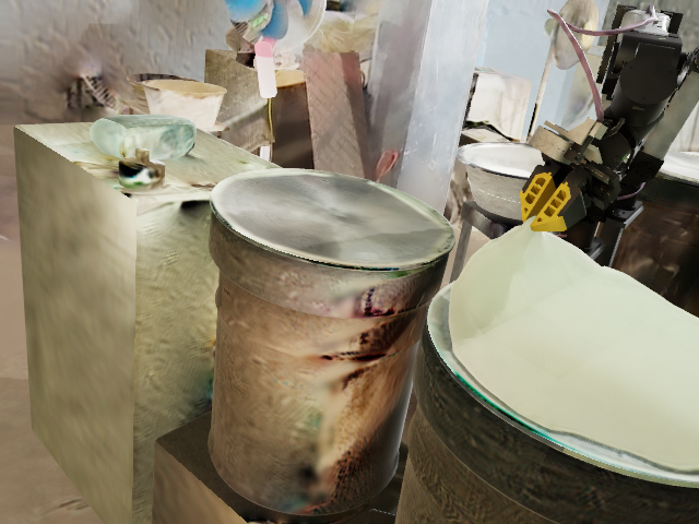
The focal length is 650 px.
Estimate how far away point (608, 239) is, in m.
1.59
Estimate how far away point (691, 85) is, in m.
1.41
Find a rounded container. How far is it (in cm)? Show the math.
Pixel: (109, 130)
Edge pixels: (90, 136), (195, 136)
Apparent size = 195 − 90 = 105 px
Physical size ≈ 20.7 cm
Depth = focal length × physical size / apparent size = 650 × 20.7 / 105 = 128.1 cm
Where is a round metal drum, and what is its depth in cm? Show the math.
Pixel: (363, 215)
Edge pixels: (209, 195), (455, 244)
Apparent size = √((455 − 209)² + (244 − 195)²) = 251 px
Physical size ≈ 37.9 cm
Depth = focal length × physical size / apparent size = 650 × 37.9 / 251 = 98.1 cm
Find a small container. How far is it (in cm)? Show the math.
Pixel: (132, 169)
Edge pixels: (119, 169), (164, 169)
Apparent size = 164 − 119 = 45 px
Physical size ≈ 7.8 cm
Depth = focal length × physical size / apparent size = 650 × 7.8 / 45 = 112.7 cm
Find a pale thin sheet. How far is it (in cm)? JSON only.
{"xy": [579, 364], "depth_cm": 67.8}
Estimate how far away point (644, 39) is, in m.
0.77
